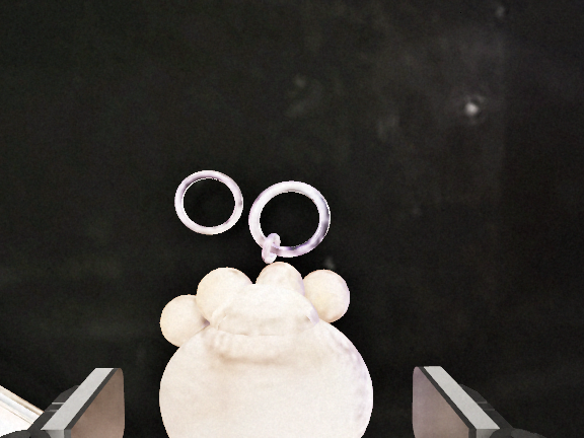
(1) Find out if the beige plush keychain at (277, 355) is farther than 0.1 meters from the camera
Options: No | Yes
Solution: Yes
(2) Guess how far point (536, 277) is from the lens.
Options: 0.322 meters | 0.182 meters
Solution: 0.182 meters
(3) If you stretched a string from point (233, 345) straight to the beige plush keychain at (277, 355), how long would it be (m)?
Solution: 0.013 meters.
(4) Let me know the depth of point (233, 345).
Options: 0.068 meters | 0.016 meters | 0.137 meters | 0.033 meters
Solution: 0.137 meters
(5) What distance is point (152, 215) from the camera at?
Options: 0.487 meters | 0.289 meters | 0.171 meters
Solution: 0.171 meters
